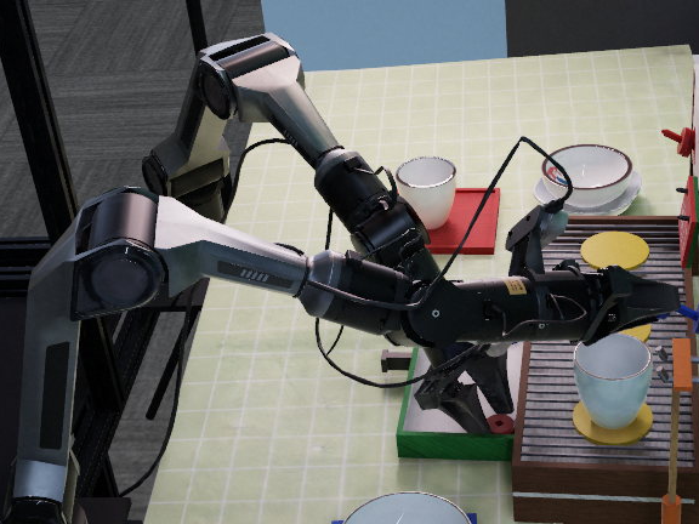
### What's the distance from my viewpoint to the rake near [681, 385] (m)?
1.09

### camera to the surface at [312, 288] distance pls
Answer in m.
1.12

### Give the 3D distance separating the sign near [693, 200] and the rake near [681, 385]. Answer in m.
0.31

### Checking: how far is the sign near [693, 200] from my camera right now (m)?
1.34

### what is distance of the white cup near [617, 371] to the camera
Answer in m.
1.34

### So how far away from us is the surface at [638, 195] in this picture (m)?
1.79

